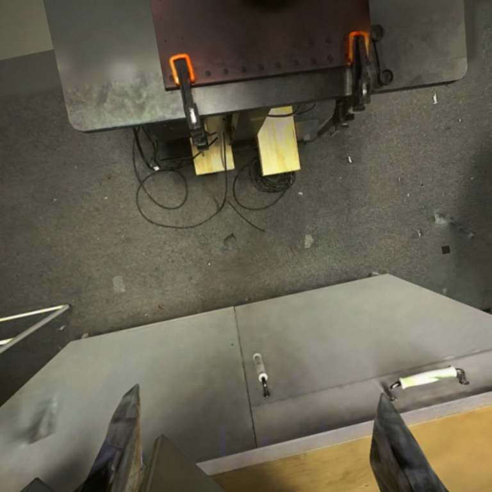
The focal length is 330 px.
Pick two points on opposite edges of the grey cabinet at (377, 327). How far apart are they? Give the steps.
True span ≈ 59.8 cm
Endpoints: (242, 357), (472, 307)
Span in pixels = √((472 − 242)² + (357 − 307)²) = 235 px
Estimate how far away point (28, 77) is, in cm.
117.9
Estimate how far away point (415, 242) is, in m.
1.38
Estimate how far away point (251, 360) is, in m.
0.80
